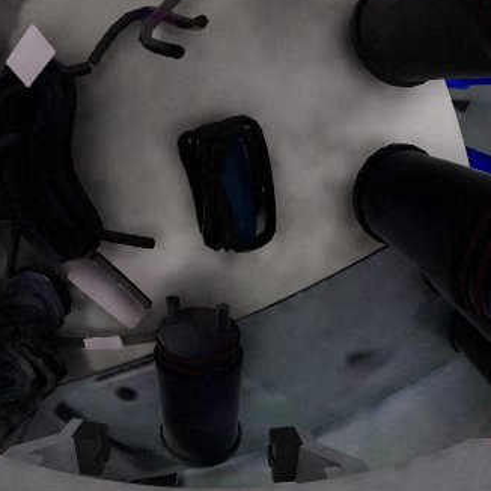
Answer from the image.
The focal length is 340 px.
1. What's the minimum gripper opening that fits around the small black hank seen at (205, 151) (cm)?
3
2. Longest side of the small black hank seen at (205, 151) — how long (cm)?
5
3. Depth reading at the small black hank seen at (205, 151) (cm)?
12
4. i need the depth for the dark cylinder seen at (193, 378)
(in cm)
13
